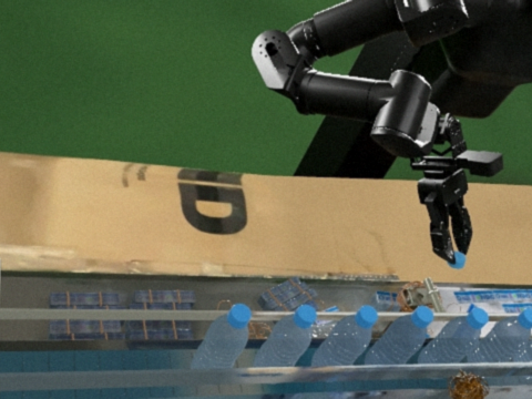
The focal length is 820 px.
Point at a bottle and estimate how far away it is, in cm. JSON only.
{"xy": [449, 345], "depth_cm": 143.5}
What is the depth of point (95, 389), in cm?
126.6
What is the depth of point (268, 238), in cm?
184.7
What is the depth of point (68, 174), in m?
1.75
